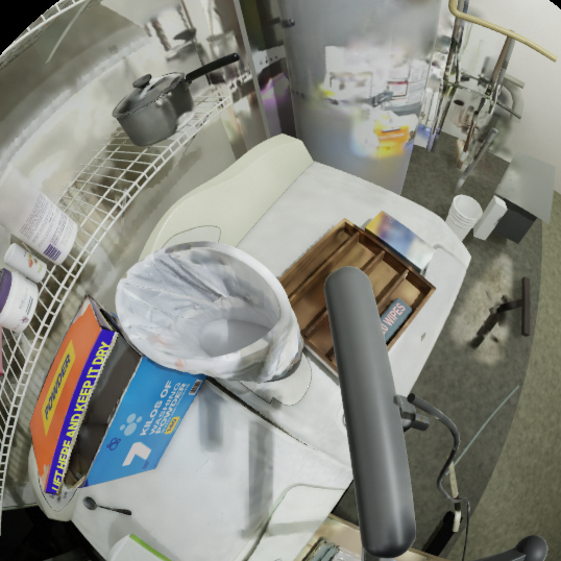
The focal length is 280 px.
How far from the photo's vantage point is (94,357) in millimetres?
310

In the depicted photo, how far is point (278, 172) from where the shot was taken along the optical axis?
76.6cm

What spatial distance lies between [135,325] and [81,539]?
2264mm

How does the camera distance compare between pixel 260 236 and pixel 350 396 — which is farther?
pixel 260 236

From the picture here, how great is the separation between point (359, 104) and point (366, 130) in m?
0.124

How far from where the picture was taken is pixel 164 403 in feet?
1.525

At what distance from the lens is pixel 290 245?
0.702m

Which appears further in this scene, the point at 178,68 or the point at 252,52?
the point at 252,52

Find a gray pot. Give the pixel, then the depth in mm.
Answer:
[143, 128], 478 mm

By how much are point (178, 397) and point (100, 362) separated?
0.763 ft

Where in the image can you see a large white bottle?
(21, 206)

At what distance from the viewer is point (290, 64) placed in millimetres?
875

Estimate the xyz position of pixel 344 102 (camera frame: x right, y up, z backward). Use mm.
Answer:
(213, 658, -868)

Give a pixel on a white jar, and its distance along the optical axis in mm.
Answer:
(20, 295), 359 mm

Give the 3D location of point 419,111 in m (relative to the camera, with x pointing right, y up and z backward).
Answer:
(0.554, 0.742, -0.938)

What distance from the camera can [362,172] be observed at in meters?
1.159

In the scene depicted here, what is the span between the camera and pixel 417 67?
0.711m

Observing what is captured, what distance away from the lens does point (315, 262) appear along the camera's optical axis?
0.658 meters

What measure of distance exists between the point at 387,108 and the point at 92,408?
49.94 inches

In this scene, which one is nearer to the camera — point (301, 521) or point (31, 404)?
point (301, 521)
